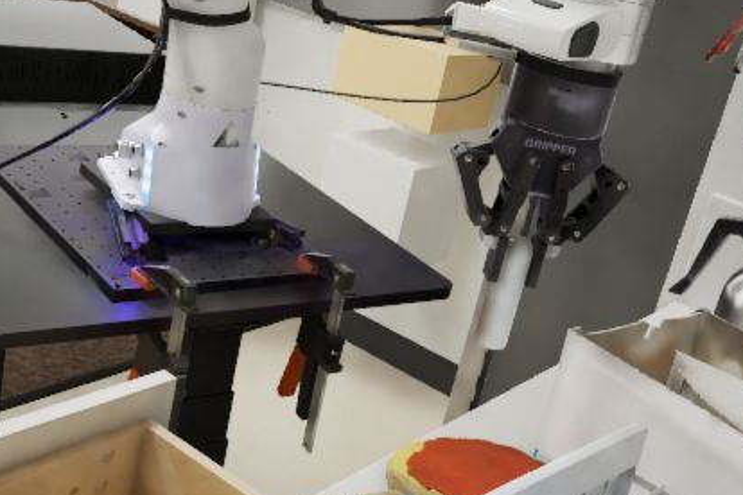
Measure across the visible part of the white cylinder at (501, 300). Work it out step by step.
Physical size ≈ 9.2 cm
Edge pixels: (488, 347), (520, 236)
Apparent size = √((520 - 488)² + (347 - 236)²) = 116 px
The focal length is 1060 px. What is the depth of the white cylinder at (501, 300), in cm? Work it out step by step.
Depth = focal length · physical size / apparent size = 1060 · 9.2 / 116 = 84.1 cm
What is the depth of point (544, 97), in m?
0.727
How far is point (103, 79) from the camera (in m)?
1.724
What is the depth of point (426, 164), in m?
2.522
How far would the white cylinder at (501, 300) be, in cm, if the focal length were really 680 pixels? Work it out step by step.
Depth = focal length · physical size / apparent size = 680 · 9.2 / 116 = 53.9 cm
